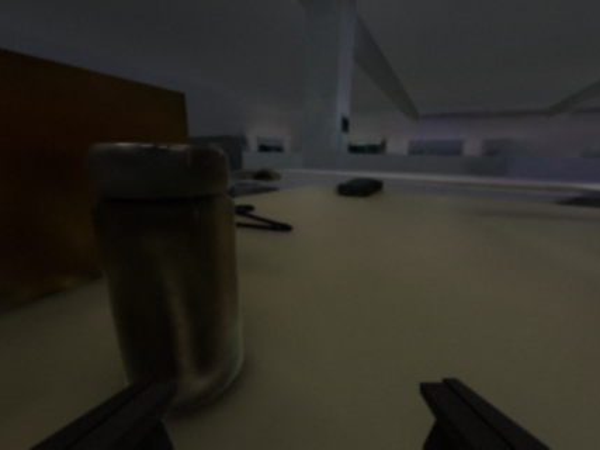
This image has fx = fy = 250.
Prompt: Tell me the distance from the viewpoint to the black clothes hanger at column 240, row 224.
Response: Maybe 55.3 centimetres.

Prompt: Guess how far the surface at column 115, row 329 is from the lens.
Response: I'd say 14.5 centimetres.

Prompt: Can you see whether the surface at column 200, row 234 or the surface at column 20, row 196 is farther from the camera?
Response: The more distant is the surface at column 20, row 196.

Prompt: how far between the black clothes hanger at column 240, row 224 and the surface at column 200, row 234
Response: That's roughly 42.6 centimetres.

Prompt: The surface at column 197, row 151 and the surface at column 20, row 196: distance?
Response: 25.0 centimetres

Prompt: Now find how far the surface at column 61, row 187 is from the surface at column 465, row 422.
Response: About 37.7 centimetres apart.

